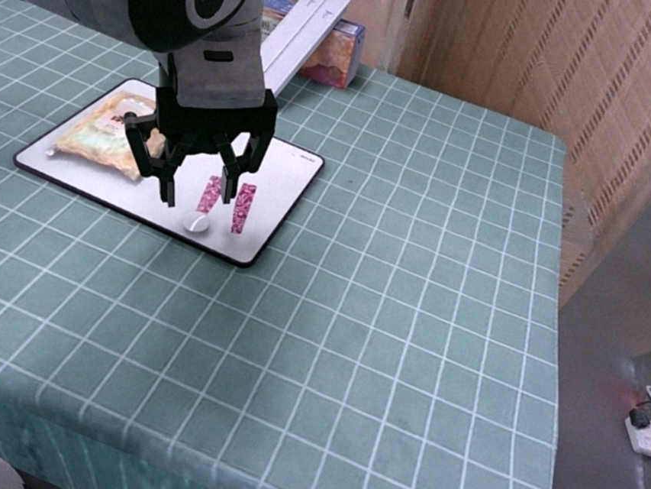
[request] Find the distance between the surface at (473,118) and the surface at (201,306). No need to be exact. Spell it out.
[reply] Fifty-seven centimetres
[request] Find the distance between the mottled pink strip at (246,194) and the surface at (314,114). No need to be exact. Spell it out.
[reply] Twenty-two centimetres
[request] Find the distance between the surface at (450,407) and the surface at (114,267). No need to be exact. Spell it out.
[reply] Thirty-six centimetres
